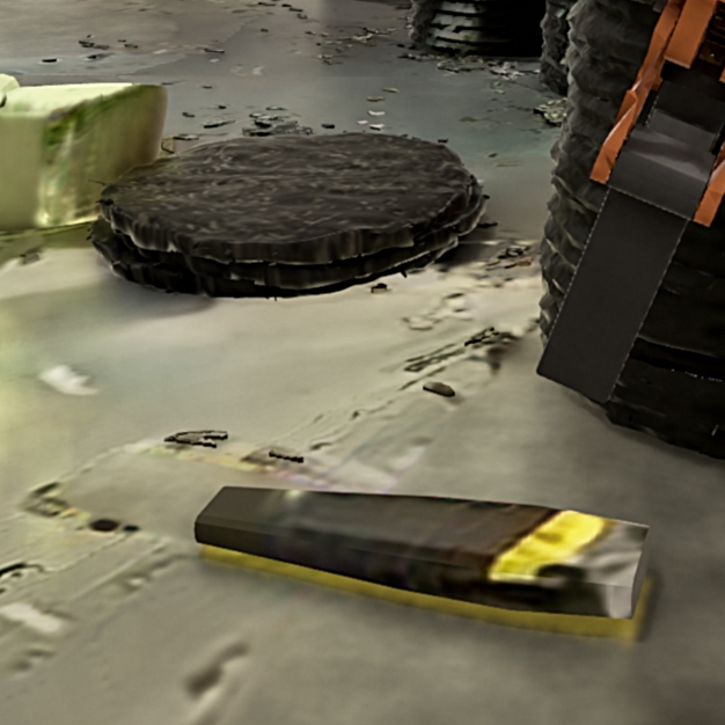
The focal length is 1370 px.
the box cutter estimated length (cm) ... 15.3
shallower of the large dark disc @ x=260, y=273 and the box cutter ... box cutter
